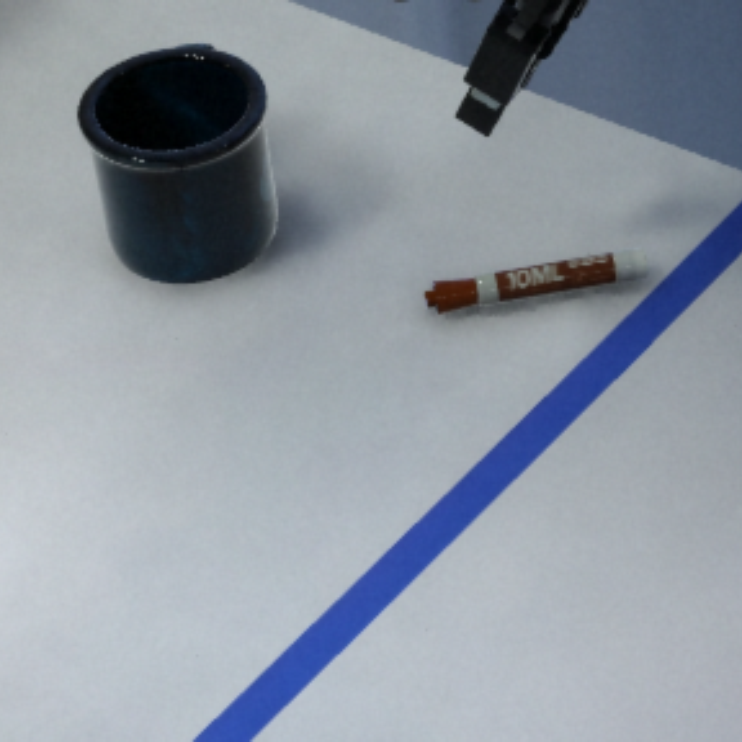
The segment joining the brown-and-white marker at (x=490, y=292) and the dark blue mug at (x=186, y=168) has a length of 0.18 m.
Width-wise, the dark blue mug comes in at 0.10 m.
